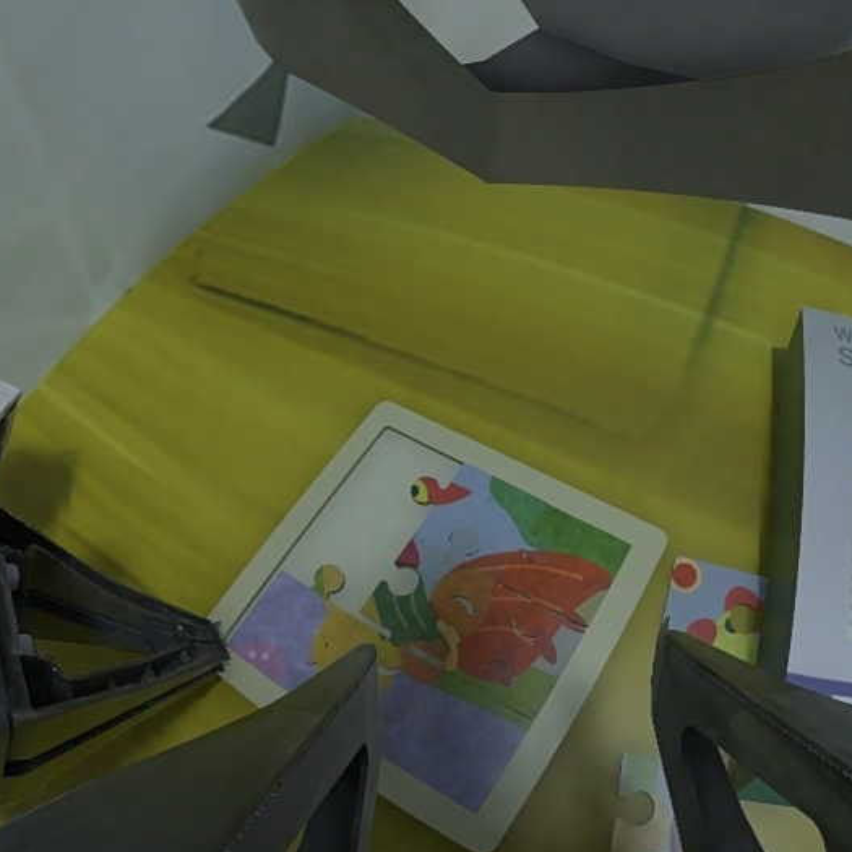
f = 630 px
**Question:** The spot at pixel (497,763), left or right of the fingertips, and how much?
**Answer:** 0.2 centimetres to the left

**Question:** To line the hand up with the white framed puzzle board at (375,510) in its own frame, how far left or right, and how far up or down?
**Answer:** 4.0 centimetres to the left, 1.1 centimetres down

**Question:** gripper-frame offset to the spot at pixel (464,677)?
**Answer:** 1.1 centimetres to the left, 4.2 centimetres down, 5.0 centimetres forward

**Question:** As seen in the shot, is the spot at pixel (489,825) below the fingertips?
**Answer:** Yes

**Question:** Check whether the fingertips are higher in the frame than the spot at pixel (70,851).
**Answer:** Yes

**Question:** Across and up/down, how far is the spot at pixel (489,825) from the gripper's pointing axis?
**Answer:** 0.4 centimetres to the left, 6.7 centimetres down

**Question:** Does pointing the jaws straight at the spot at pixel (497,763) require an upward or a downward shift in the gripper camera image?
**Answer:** Down

